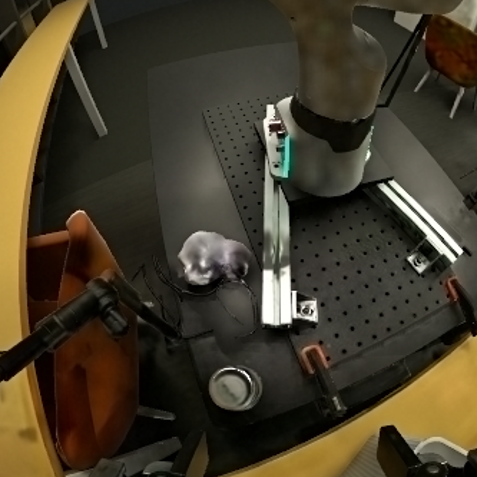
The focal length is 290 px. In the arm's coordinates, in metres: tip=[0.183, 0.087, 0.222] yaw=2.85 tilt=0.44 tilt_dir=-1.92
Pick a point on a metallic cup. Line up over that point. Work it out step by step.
Metallic cup: pixel (241, 388)
Where the gripper would land: (278, 405)
Gap right in the image ≈ -0.043 m
Gap up in the image ≈ 0.025 m
Image right, in the arm's axes = (cos(yaw), sin(yaw)) = (cos(2.85), sin(2.85)) = (-0.958, 0.287)
Image up, in the arm's axes = (-sin(yaw), cos(yaw)) = (-0.287, -0.958)
Move = gap right × image right + gap up × image up = -0.043 × (-0.958, 0.287) + 0.025 × (-0.287, -0.958) = (0.034, -0.036) m
New position = tip + move = (0.183, 0.087) + (0.034, -0.036) = (0.217, 0.051) m
Length of the move = √(0.034² + (-0.036)²) = 0.050 m
Already lined up (within 0.02 m)? 0.050 ≥ 0.02, so no
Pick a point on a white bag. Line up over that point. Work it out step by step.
White bag: pixel (199, 254)
Where the gripper would land: (278, 405)
Gap right in the image ≈ -0.116 m
Gap up in the image ≈ 0.209 m
Image right, in the arm's axes = (cos(yaw), sin(yaw)) = (cos(2.85), sin(2.85)) = (-0.958, 0.287)
Image up, in the arm's axes = (-sin(yaw), cos(yaw)) = (-0.287, -0.958)
Move = gap right × image right + gap up × image up = -0.116 × (-0.958, 0.287) + 0.209 × (-0.287, -0.958) = (0.051, -0.234) m
New position = tip + move = (0.183, 0.087) + (0.051, -0.234) = (0.234, -0.147) m
Length of the move = √(0.051² + (-0.234)²) = 0.239 m
Already lined up (within 0.02 m)? 0.239 ≥ 0.02, so no
